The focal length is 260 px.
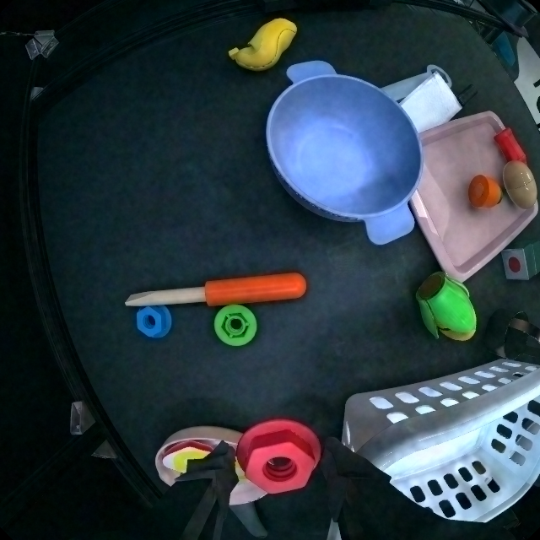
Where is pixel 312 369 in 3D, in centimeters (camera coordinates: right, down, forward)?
(3.8, 8.9, 21.5)

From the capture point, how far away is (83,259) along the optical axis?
0.21 m

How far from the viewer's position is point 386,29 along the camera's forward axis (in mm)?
207

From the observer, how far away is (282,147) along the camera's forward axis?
194mm

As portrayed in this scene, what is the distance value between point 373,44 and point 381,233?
0.849 ft

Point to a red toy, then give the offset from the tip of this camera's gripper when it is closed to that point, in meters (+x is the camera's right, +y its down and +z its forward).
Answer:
(296,435), offset (0.006, -0.007, 0.001)

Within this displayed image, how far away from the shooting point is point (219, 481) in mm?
61

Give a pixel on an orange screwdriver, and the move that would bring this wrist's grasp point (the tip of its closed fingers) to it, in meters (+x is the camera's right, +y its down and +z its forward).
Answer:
[253,288], offset (-0.016, -0.057, 0.108)

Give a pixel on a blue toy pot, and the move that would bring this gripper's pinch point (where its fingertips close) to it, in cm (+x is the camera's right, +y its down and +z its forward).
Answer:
(353, 133), offset (7.2, -19.6, 12.1)

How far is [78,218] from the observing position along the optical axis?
0.21 m

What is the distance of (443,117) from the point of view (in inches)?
8.05

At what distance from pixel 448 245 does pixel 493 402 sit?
154 mm

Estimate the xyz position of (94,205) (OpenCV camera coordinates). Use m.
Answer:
(-0.176, -0.065, 0.211)

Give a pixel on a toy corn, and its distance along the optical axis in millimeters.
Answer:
(453,311), 170 millimeters

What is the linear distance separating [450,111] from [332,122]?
15.6 cm

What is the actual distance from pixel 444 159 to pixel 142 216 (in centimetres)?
30.7

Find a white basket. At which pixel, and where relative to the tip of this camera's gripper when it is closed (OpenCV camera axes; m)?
(426,421), offset (0.086, 0.016, 0.026)

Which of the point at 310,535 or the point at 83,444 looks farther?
the point at 310,535

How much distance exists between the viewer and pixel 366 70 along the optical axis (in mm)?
209

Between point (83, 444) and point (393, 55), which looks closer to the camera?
point (83, 444)

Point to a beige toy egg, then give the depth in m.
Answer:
(510, 176), 0.185 m

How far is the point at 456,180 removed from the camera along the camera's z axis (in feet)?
0.69
